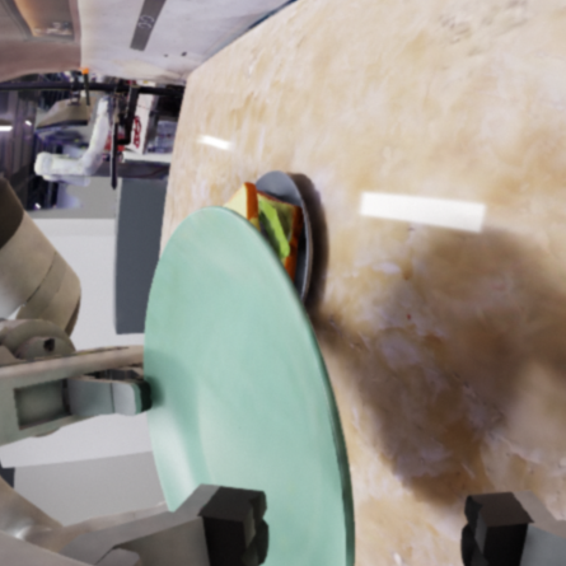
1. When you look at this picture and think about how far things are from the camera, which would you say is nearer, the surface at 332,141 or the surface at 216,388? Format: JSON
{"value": "surface at 216,388"}
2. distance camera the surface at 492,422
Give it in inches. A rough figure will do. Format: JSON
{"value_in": 8}
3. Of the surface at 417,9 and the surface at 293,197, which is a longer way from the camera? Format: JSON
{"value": "surface at 293,197"}
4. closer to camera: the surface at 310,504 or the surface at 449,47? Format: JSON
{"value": "surface at 310,504"}
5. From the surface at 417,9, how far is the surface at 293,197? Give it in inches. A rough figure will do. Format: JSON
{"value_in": 8}
